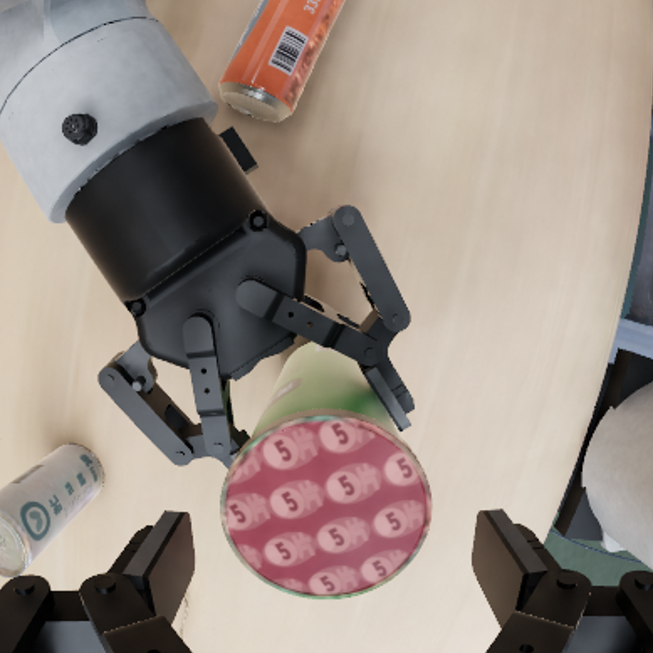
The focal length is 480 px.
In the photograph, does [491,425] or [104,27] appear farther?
[491,425]

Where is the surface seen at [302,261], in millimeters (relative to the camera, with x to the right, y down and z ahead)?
(-10, -27, 197)

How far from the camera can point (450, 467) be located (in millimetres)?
365

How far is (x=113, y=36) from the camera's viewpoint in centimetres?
14.1

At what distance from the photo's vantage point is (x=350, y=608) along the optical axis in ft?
1.24

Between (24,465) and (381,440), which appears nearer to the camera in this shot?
(381,440)

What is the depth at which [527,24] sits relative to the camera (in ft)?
1.07

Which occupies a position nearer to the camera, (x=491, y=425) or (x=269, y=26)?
(x=269, y=26)

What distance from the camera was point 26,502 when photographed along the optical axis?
0.25 metres

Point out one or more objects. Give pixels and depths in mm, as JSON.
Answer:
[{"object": "orange can", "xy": [291, 54], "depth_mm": 280}]

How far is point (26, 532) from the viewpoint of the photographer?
23.7 cm

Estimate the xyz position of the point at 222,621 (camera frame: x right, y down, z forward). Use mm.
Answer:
(-97, 274, 379)

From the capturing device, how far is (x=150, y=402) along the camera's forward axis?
205 mm

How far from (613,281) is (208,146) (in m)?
0.34

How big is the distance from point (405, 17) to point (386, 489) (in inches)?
13.90

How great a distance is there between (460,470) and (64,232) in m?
0.37

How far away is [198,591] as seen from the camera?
375mm

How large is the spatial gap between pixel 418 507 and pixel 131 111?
0.547ft
